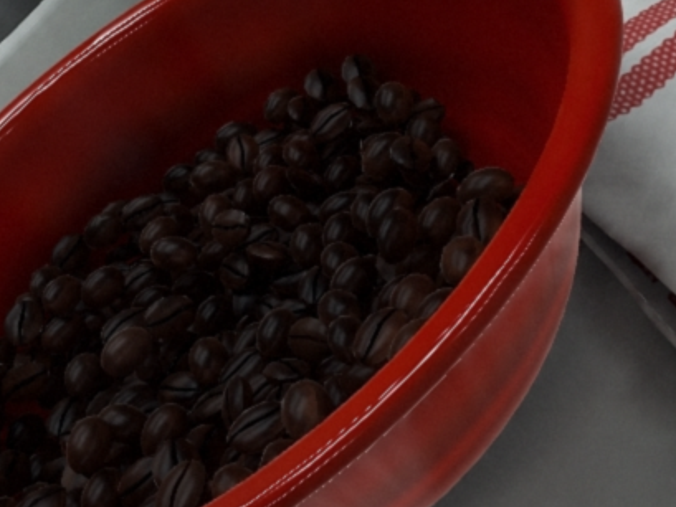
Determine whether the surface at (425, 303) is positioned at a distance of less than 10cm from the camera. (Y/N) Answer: N.
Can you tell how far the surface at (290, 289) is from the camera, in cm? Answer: Approximately 19.8cm.
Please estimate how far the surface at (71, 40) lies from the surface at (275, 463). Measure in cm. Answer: Approximately 30.6cm.
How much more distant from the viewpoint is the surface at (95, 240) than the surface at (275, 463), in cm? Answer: Approximately 11.7cm.
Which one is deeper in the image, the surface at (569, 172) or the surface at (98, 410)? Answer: The surface at (98, 410).
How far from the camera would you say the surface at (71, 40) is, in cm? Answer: Approximately 38.2cm.
